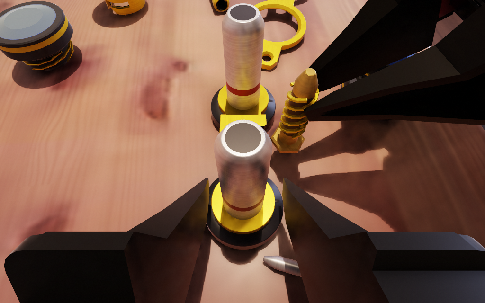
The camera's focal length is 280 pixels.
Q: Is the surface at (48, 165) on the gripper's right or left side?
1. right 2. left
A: 2
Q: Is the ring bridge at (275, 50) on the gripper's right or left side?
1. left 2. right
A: 2
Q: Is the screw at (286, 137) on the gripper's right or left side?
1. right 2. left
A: 1
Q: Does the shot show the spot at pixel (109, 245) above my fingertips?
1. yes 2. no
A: 2
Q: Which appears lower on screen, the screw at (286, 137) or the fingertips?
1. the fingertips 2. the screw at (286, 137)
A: 1
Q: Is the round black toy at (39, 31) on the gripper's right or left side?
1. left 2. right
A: 1
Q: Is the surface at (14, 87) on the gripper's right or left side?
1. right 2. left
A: 2
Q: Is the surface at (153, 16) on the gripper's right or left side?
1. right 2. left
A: 2
